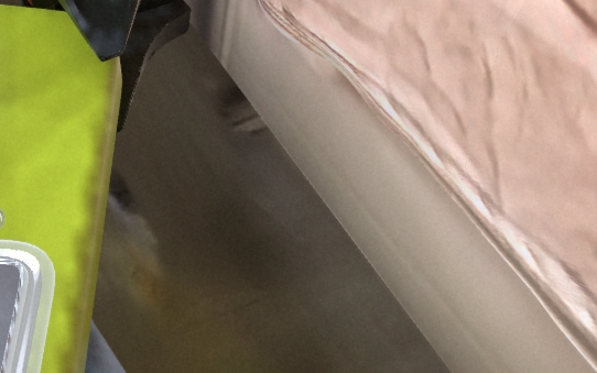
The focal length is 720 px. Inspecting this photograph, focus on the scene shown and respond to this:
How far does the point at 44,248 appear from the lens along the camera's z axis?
0.304 m

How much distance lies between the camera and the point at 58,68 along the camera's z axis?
1.233ft

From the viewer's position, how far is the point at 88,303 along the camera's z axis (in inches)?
12.11

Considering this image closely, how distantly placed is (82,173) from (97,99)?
50 mm

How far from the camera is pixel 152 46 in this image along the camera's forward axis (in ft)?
1.503

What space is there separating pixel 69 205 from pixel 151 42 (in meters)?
0.165

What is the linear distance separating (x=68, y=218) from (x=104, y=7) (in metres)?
0.117

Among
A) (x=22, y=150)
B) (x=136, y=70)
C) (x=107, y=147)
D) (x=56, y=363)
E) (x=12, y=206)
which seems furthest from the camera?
(x=136, y=70)

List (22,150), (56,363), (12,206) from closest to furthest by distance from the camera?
(56,363)
(12,206)
(22,150)

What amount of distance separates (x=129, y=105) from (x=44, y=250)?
5.47 inches

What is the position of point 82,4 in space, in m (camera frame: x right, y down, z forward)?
(-0.109, -0.091, 0.366)

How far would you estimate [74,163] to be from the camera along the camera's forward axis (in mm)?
337

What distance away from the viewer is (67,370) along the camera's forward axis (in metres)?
0.274

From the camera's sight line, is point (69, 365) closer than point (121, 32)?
Yes

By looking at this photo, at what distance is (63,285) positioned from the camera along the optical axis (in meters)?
0.294

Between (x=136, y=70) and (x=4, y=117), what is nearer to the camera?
(x=4, y=117)

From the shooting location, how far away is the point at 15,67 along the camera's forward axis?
371 mm

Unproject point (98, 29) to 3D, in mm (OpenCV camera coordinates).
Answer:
(-99, -78, 361)

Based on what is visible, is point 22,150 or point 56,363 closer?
point 56,363

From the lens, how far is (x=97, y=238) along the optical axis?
33.0 centimetres

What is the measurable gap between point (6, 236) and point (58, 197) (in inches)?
1.14

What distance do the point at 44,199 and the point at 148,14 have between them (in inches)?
7.36

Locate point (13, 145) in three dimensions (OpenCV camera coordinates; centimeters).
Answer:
(-13.2, -1.9, 33.6)
